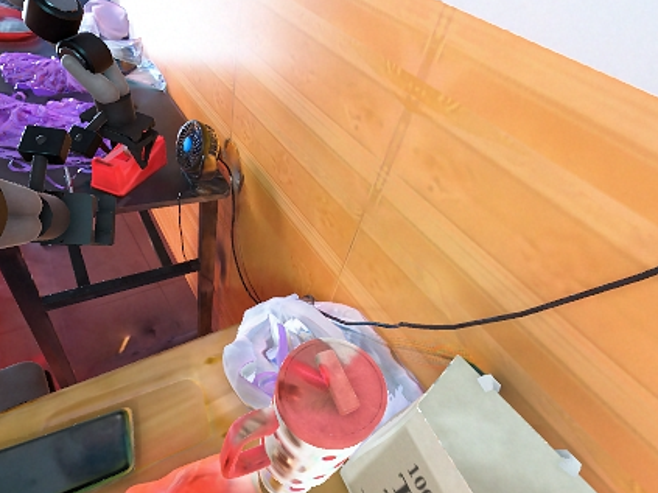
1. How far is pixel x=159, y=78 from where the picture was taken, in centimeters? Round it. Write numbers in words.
One hundred fourteen centimetres
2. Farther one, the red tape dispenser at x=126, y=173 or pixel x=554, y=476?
The red tape dispenser at x=126, y=173
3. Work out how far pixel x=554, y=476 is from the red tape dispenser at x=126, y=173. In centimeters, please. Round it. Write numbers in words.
Seventy-nine centimetres
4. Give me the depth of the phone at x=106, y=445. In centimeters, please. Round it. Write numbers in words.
Forty-three centimetres
